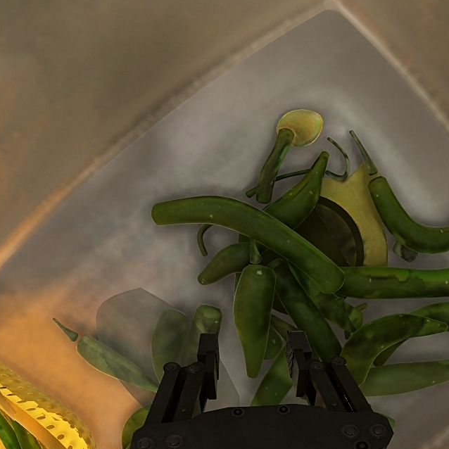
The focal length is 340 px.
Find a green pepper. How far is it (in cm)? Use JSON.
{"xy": [255, 320], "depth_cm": 18.6}
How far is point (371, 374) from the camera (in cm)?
20.2
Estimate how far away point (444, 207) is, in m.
0.21
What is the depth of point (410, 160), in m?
0.22
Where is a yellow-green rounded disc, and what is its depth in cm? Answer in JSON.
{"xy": [308, 127], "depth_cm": 21.9}
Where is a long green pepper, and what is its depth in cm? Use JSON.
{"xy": [261, 224], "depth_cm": 19.8}
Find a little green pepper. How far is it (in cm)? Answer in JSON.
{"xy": [239, 253], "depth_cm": 20.2}
